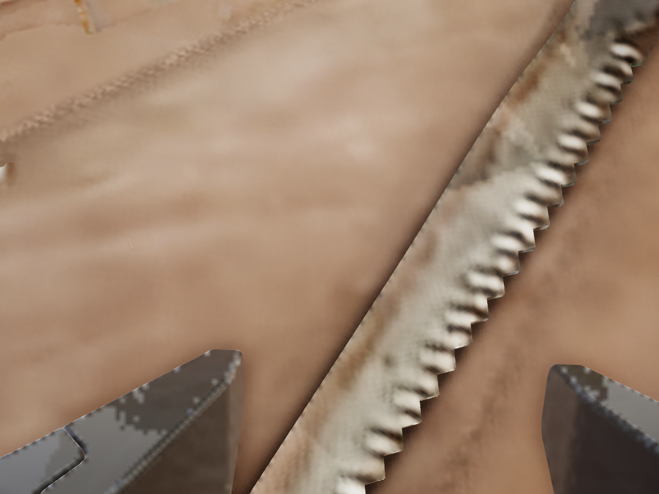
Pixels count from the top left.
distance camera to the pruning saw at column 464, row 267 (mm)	145
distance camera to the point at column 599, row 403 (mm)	92
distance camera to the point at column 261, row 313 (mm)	146
